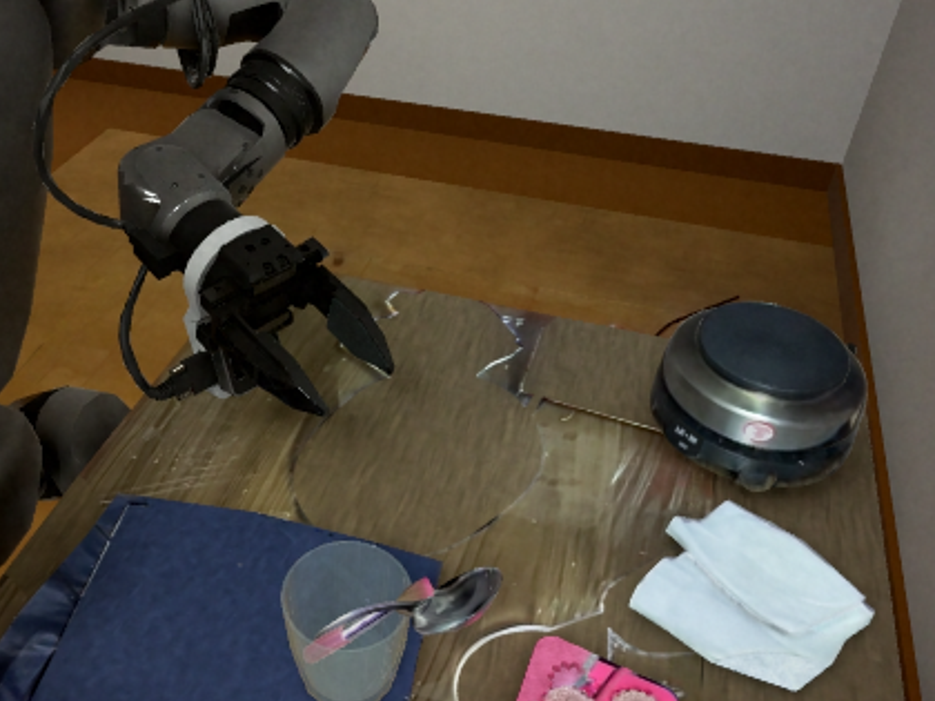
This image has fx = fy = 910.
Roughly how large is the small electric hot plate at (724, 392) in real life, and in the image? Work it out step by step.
Physical size ≈ 14.3 cm
Edge pixels: (719, 476), (801, 312)
Size in pixels = √((801 − 719)² + (476 − 312)²) = 183 px
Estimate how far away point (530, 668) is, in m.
0.53
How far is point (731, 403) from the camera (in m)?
0.63
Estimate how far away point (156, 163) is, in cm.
52.5
